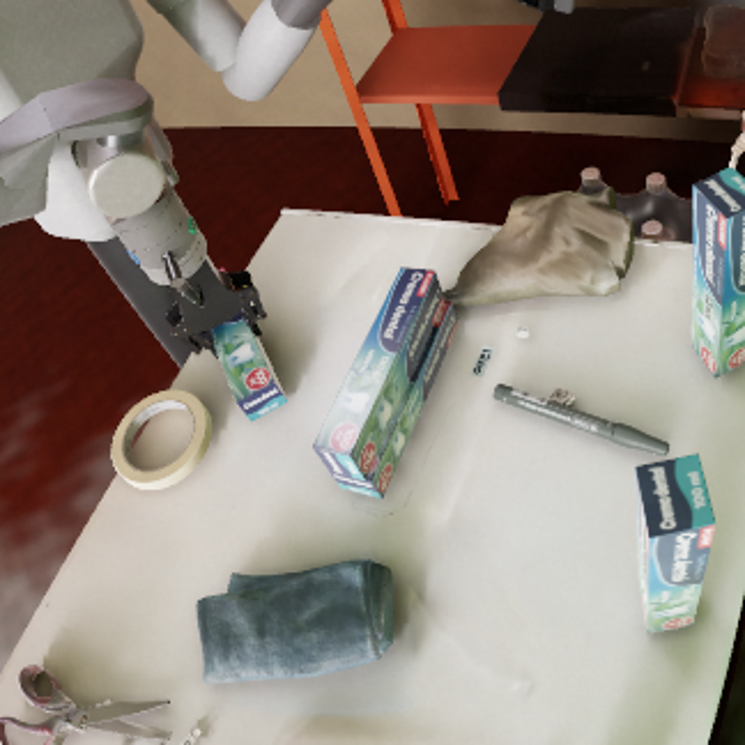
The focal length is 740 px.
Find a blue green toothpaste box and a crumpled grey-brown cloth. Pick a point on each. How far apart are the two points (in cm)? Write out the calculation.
Blue green toothpaste box: pixel (251, 380), depth: about 64.9 cm
Crumpled grey-brown cloth: pixel (601, 242), depth: about 63.7 cm
Difference in the image plane: about 33.6 cm
Depth difference = 64.9 - 63.7 = 1.2 cm
Straight-line distance = sqrt(difference in the image plane^2 + depth difference^2) = sqrt(33.6^2 + 1.2^2) = 33.6 cm
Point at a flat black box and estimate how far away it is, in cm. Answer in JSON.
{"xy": [635, 79], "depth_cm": 132.3}
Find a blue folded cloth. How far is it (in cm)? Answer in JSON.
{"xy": [341, 596], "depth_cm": 48.8}
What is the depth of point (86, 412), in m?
2.025
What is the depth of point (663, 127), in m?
2.124
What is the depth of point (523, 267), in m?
0.649
